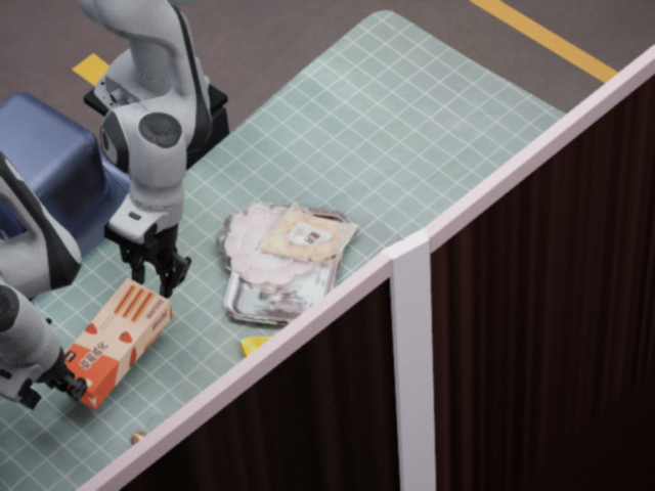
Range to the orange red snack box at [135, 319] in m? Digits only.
3.60
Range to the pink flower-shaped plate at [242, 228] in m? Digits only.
3.81
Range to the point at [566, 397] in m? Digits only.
3.12
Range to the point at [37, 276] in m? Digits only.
3.31
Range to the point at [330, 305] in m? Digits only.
2.47
